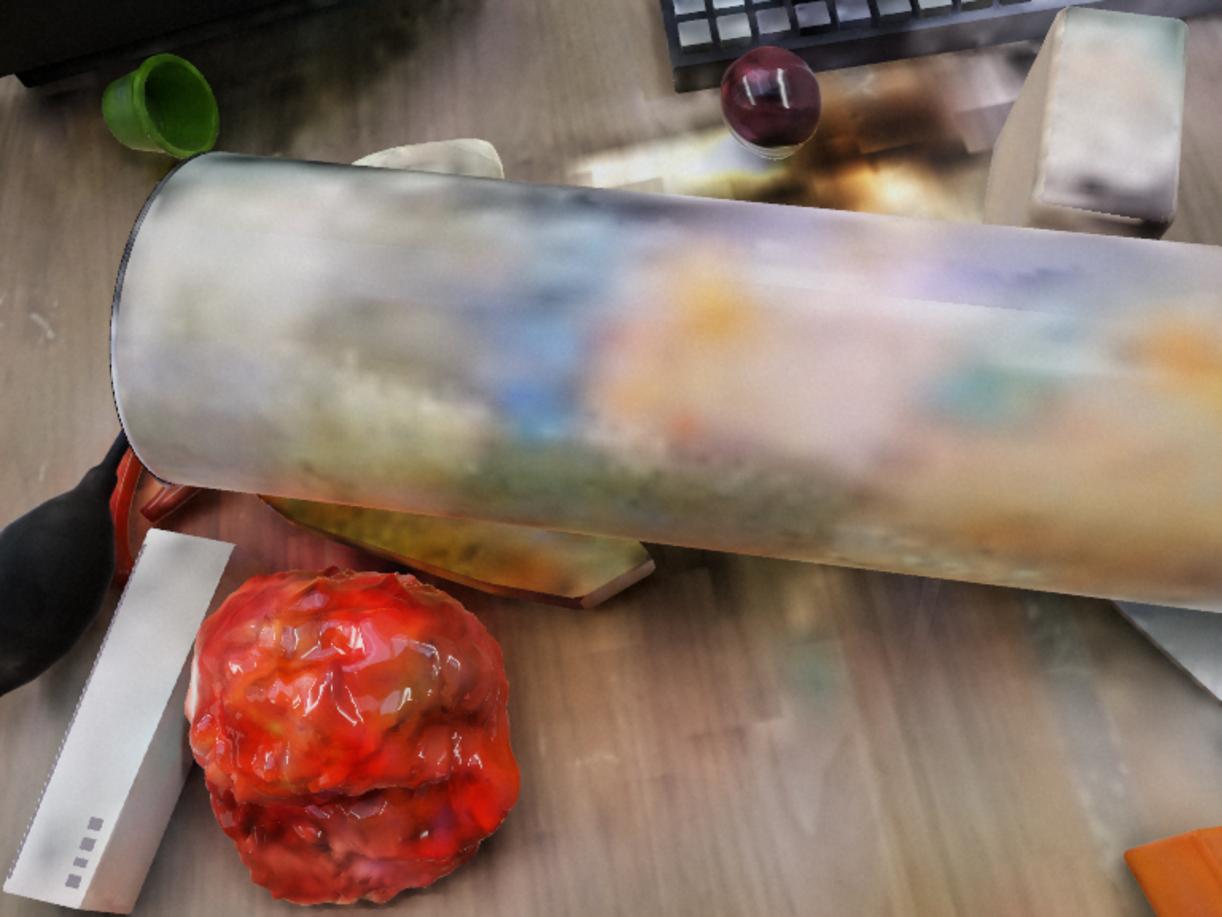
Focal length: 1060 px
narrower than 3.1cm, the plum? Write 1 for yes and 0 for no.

0

